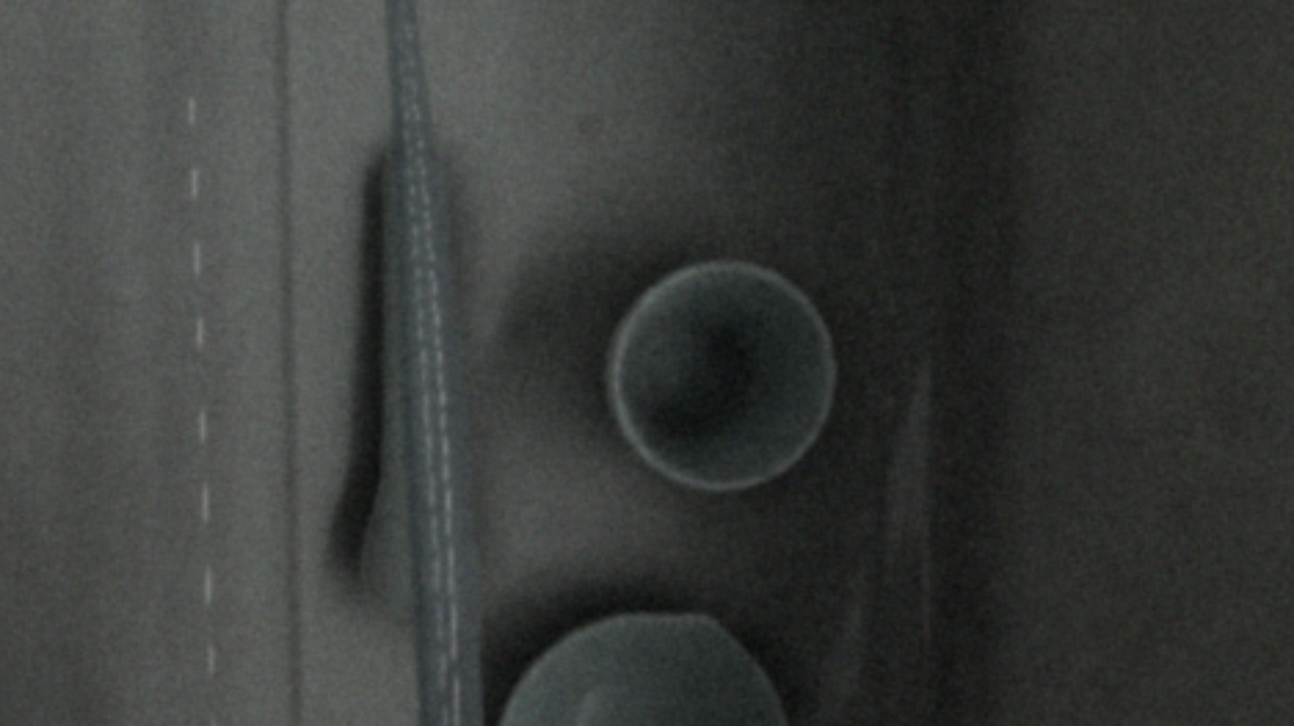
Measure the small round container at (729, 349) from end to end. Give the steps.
Physical span ≈ 4.4 cm
Edge pixels: (640, 456), (802, 294)
Span in pixels = √((802 − 640)² + (456 − 294)²) = 229 px
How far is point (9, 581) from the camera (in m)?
0.145
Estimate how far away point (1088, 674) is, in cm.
19.1
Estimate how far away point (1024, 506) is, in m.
0.211
